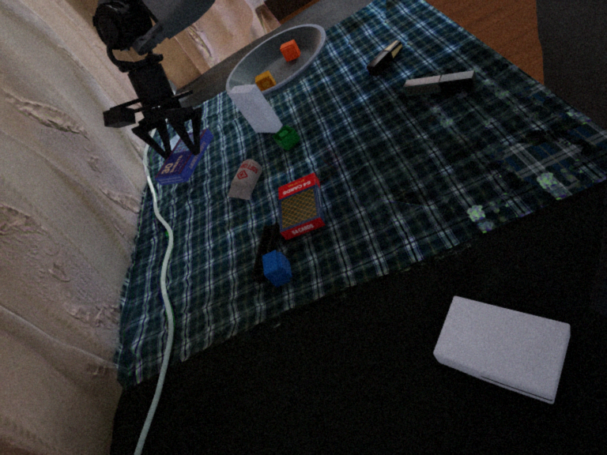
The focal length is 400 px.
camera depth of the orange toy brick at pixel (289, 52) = 85 cm
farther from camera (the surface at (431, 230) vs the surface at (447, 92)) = the surface at (447, 92)
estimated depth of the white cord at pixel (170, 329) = 54 cm
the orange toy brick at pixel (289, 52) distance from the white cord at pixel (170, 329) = 61 cm
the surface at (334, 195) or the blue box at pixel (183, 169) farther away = the blue box at pixel (183, 169)
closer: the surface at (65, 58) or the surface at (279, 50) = the surface at (65, 58)
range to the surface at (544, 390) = 30 cm
